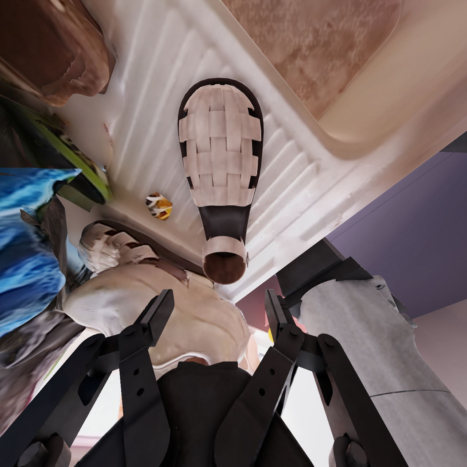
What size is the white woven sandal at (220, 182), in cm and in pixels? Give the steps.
Real size ~ 24.5 cm
Edge pixels: (220, 77), (220, 284)
Size in the image = 284 - 77 = 207 px
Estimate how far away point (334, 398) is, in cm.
6.7
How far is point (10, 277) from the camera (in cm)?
11.1
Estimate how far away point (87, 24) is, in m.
0.108
